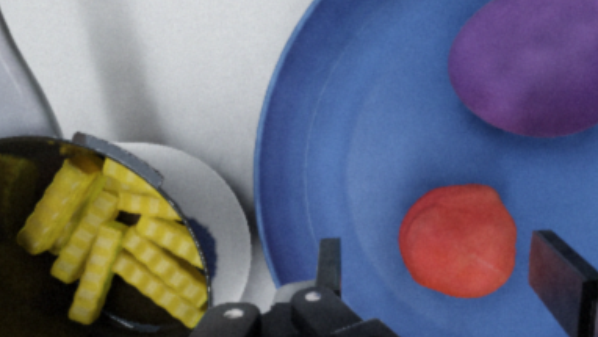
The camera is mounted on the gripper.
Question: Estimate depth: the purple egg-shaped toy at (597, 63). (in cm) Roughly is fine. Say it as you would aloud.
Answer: Seventeen centimetres

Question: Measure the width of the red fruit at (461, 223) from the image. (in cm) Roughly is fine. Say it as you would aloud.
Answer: Five centimetres

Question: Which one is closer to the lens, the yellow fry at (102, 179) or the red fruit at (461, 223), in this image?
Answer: The red fruit

